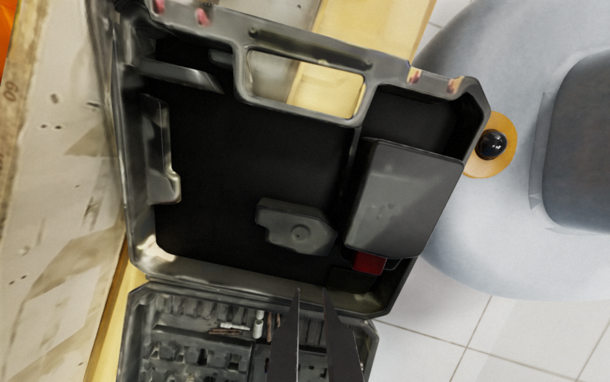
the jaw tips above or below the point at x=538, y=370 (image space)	above
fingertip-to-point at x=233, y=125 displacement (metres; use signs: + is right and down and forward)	[-0.075, -0.107, 0.097]
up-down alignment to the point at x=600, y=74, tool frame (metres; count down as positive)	-0.162
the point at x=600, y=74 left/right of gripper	right
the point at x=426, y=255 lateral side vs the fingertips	right
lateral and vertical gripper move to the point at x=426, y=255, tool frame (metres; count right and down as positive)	[0.228, 0.129]
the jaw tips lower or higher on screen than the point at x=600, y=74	lower
